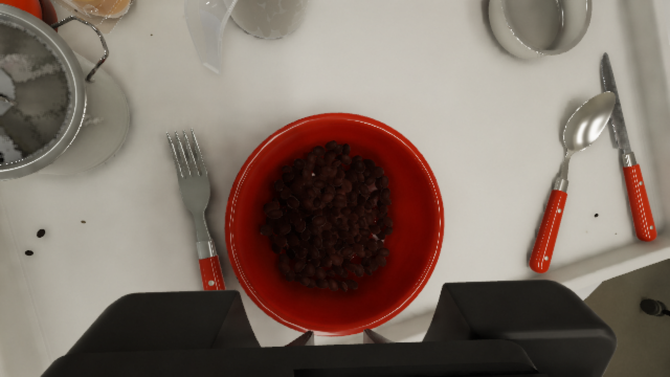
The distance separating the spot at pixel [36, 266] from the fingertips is 247 mm.
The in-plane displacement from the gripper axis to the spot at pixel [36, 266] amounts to 230 mm left and 22 mm down.
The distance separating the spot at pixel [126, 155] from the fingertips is 219 mm.
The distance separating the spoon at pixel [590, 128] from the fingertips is 345 mm.
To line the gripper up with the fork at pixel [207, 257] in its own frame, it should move 104 mm left and 24 mm down.
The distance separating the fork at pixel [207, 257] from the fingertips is 145 mm.
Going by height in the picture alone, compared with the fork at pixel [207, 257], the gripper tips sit lower.
